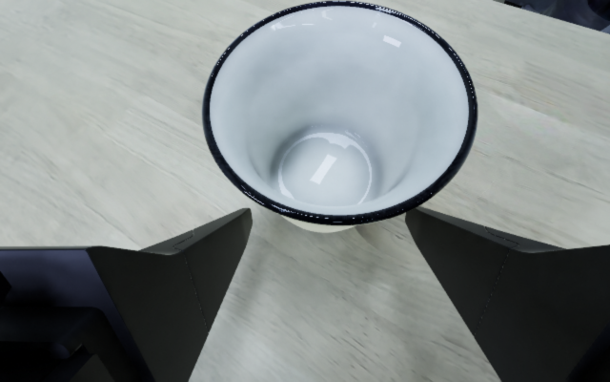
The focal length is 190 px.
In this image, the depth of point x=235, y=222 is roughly 3.5 in.
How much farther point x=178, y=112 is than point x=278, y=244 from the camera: 1.5 in.
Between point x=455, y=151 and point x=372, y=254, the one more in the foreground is point x=455, y=151.
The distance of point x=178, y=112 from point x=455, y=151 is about 8.1 in.
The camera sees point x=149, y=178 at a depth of 6.2 in.
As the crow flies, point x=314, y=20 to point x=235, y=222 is 3.8 in.
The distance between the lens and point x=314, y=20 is 3.4 in.
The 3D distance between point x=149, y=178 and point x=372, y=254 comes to 7.2 in.
